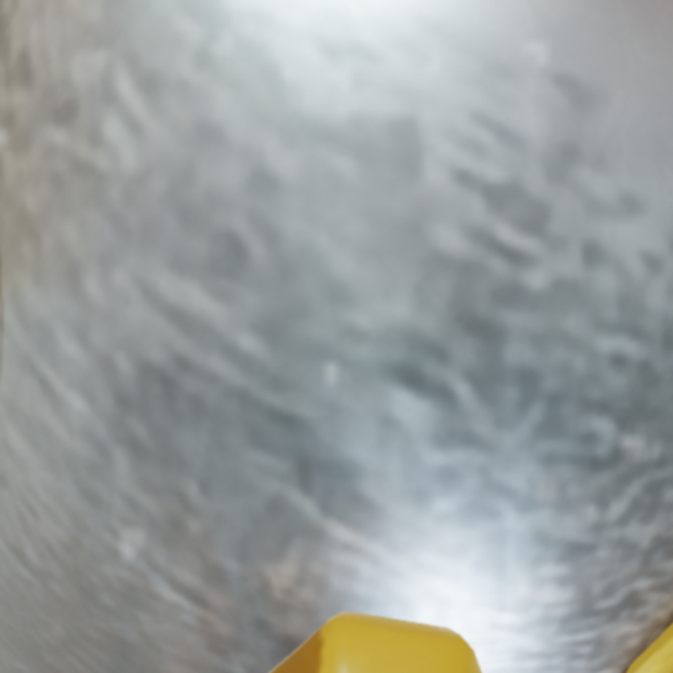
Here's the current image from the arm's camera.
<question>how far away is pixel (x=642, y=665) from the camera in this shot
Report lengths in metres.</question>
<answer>0.077 m.</answer>
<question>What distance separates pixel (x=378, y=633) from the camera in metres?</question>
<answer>0.063 m.</answer>
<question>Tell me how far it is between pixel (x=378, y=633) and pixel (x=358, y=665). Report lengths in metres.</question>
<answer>0.006 m.</answer>
